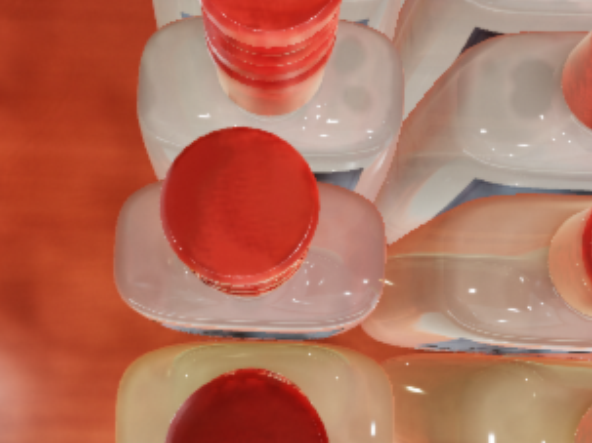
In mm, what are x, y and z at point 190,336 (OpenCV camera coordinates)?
(-38, 42, 249)

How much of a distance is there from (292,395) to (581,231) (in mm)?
59

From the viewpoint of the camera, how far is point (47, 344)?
0.246m

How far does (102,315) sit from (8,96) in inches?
3.56

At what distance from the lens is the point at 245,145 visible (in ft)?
0.322

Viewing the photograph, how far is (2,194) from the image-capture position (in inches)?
10.06

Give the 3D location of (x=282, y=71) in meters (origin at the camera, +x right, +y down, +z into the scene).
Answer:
(-0.002, -0.024, 0.114)

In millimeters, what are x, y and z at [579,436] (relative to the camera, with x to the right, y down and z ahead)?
(50, 39, 126)

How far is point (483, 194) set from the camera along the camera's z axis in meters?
0.163

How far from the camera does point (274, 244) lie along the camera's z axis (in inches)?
3.77

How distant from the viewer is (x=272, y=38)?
0.101 metres

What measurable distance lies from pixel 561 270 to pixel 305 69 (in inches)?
2.28

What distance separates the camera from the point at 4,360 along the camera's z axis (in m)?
0.245

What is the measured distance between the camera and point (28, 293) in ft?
0.818

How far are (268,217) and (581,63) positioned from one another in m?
0.070

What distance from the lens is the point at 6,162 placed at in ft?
0.846

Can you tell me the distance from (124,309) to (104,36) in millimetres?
104

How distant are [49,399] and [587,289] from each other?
190 mm
